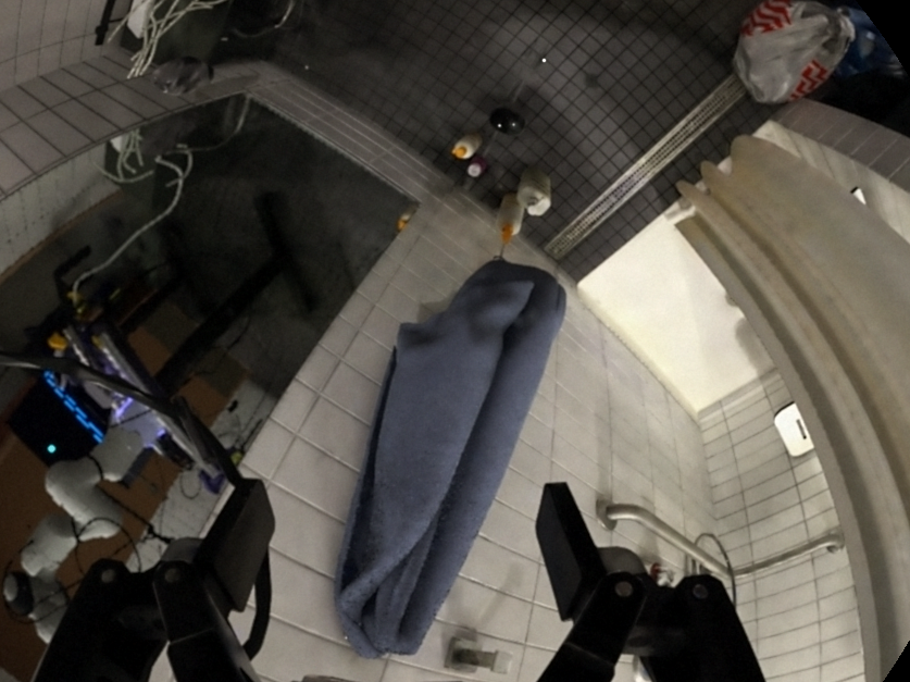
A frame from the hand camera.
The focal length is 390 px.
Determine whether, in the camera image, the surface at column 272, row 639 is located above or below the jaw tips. The surface at column 272, row 639 appears below the jaw tips in the camera image.
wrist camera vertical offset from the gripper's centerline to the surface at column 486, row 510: Offset is 245 mm down.
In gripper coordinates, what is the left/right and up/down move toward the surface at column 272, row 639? The in-plane displacement from the gripper axis to the surface at column 272, row 639 amounts to 163 mm left and 327 mm down.
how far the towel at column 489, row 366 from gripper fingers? About 415 mm straight-line.
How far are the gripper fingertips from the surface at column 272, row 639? Distance is 376 mm.
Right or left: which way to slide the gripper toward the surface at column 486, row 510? Should be right.
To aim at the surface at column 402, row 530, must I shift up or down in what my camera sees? Move the hand down.
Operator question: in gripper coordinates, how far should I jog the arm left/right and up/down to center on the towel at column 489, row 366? The gripper should go 96 mm right and 118 mm down.
